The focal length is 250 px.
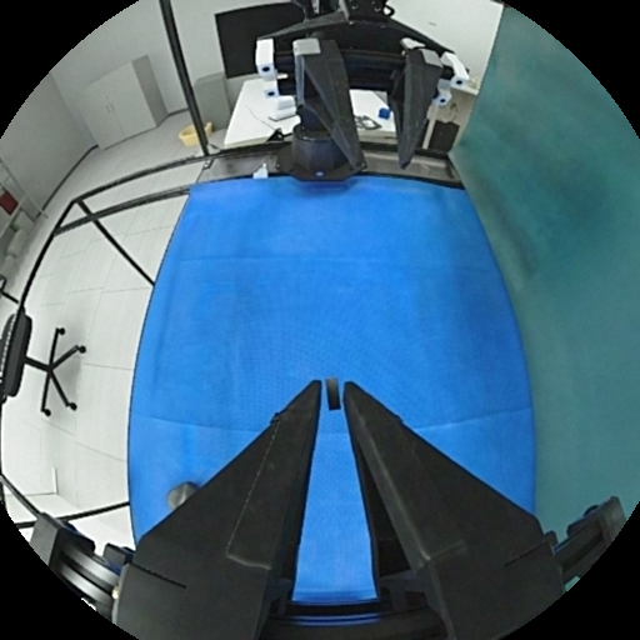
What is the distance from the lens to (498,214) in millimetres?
426

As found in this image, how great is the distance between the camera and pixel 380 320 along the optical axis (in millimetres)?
387

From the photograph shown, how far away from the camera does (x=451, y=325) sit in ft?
1.26

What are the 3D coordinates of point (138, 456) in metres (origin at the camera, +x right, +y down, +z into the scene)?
(-0.296, 0.223, 0.295)

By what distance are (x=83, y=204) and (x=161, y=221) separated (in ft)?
3.08

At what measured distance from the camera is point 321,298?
0.40 metres

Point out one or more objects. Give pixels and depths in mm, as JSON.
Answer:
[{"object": "small dark strip", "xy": [330, 383], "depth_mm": 96}]

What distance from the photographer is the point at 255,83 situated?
39.74 inches

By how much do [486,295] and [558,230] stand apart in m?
0.19

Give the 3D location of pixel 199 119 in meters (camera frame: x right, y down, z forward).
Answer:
(-0.316, -0.526, 0.463)

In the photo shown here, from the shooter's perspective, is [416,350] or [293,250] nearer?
[416,350]

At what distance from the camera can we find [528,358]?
13.75 inches

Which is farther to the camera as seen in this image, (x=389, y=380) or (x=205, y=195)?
(x=205, y=195)

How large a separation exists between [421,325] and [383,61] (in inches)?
14.01

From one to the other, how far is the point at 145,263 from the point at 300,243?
1440mm

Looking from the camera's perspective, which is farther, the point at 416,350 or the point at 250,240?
the point at 250,240

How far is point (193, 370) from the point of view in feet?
1.17

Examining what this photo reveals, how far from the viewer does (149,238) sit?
4.713 feet
